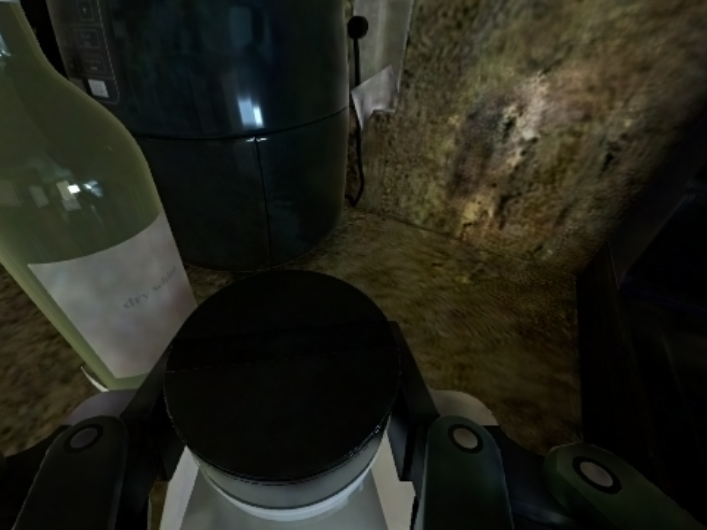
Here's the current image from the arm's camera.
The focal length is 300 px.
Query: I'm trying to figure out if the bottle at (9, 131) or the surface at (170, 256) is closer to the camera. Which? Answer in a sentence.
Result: In the depth comparison of the bottle at (9, 131) and the surface at (170, 256), the closer one is the bottle at (9, 131).
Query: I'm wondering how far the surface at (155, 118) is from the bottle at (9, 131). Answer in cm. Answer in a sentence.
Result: The vector from the bottle at (9, 131) to the surface at (155, 118) has a length of 15.5 cm.
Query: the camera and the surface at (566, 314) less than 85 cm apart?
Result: Yes
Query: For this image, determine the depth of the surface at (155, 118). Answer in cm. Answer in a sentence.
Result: Along the camera's viewing axis, the surface at (155, 118) is 21.6 cm out.
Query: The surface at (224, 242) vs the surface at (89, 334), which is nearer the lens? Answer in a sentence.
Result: Between the surface at (224, 242) and the surface at (89, 334), the one that comes first in depth is the surface at (89, 334).
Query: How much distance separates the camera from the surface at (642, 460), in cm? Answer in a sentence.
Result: Along the camera's viewing axis, the surface at (642, 460) is 20.0 cm out.
